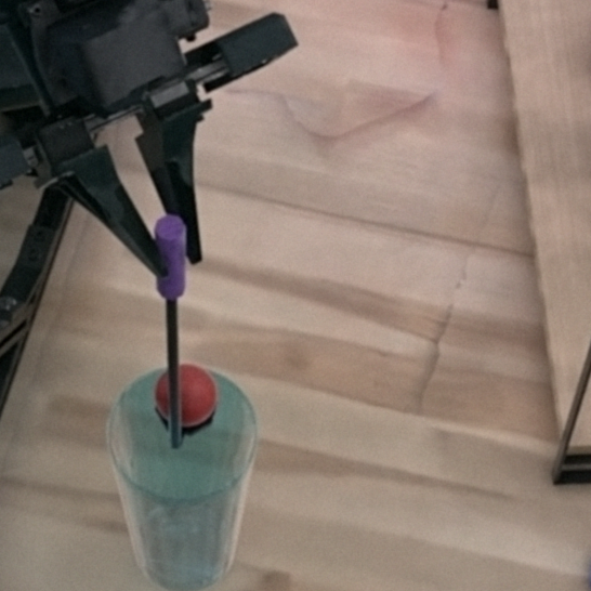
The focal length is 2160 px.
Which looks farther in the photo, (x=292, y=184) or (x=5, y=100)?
(x=292, y=184)

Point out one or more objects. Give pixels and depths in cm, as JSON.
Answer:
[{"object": "purple-handled utensil", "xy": [173, 253], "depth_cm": 104.4}]

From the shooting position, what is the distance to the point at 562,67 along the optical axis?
1546mm

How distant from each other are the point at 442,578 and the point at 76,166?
481mm

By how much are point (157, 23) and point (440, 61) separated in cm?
65.1

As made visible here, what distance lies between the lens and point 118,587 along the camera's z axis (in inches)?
53.88

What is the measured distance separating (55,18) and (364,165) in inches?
22.07

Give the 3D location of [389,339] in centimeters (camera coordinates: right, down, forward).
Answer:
(6.4, 3.0, 147.2)

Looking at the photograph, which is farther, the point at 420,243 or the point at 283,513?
the point at 420,243

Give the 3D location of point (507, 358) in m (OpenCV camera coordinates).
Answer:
(0.144, 0.043, 1.467)

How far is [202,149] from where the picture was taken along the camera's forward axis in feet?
5.08

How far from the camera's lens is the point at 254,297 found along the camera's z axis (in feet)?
4.88

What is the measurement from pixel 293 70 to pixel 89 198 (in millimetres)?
557

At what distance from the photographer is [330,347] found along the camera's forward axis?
1.47 metres

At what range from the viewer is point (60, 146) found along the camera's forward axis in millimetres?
1019

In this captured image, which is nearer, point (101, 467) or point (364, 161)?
point (101, 467)

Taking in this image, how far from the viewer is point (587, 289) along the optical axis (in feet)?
4.75

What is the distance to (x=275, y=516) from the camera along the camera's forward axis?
1399 mm
